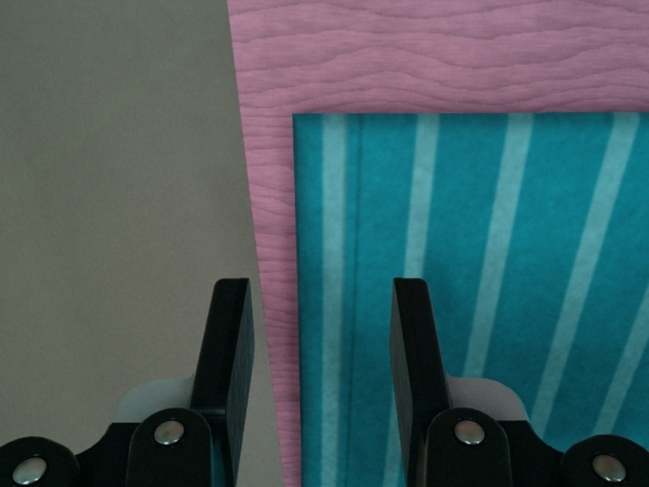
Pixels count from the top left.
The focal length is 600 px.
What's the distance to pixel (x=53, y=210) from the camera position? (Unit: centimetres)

Maybe 29.4 centimetres.

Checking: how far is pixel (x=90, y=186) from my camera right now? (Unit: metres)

The camera is 0.287 metres from pixel (x=90, y=186).

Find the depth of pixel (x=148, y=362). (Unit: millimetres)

It's roughly 350 millimetres from the lens.

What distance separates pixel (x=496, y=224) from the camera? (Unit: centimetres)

About 18.4 centimetres from the camera.

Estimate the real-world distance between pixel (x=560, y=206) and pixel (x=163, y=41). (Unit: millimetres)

The distance is about 171 millimetres.

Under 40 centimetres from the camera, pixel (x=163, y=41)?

Yes

